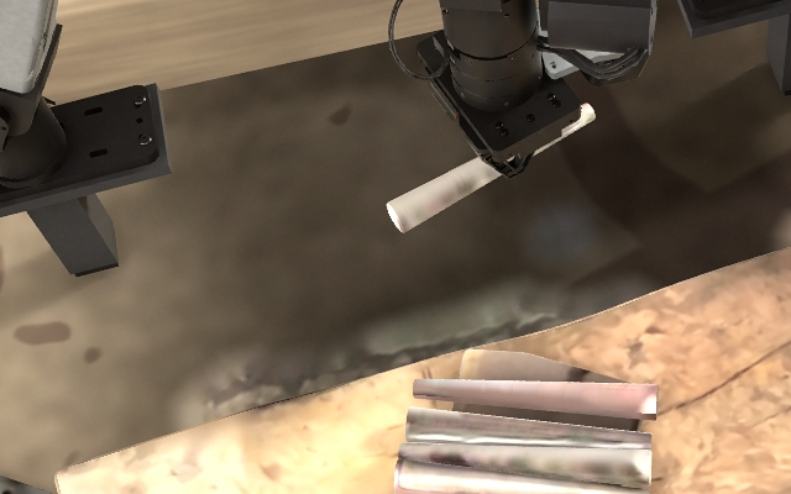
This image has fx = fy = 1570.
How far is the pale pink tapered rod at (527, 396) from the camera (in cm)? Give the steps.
True size ~ 16.0 cm
Opposite edges: (413, 392), (657, 402)
Size in the image = sqrt((657 - 413)**2 + (402 - 392)**2) = 244 px
Depth = focal length * true size / size in the image = 1570 * 16.0 / 244 = 103.0 cm
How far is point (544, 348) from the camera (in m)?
1.077
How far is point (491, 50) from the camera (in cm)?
93.0
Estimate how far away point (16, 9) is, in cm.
100.2
